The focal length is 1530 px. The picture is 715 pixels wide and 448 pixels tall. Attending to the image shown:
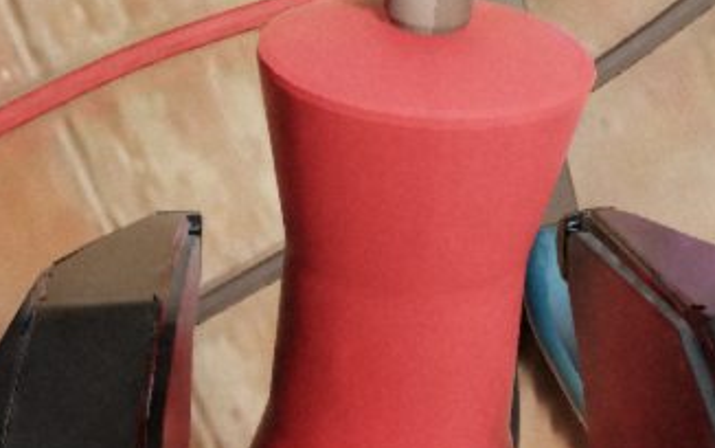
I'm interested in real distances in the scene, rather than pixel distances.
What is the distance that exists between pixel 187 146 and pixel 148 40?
17mm

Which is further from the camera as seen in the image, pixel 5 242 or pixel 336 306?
pixel 5 242

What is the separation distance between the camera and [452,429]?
0.09 m

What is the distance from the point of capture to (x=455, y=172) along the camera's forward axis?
84 millimetres

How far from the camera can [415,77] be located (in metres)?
0.08

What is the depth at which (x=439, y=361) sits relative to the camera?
0.09 metres

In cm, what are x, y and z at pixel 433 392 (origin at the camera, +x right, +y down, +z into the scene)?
(0.5, 1.0, 9.2)

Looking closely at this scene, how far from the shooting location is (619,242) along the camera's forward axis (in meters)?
0.10

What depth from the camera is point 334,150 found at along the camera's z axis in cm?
8.4

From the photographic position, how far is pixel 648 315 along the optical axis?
86 millimetres

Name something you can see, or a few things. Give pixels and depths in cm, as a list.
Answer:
- red screwdriver (422, 273): 8.8 cm

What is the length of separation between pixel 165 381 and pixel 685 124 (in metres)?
0.16

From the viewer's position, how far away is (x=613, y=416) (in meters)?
0.10

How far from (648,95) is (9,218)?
3.76 inches

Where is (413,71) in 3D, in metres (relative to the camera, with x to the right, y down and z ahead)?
(0.003, -0.008, 0.084)
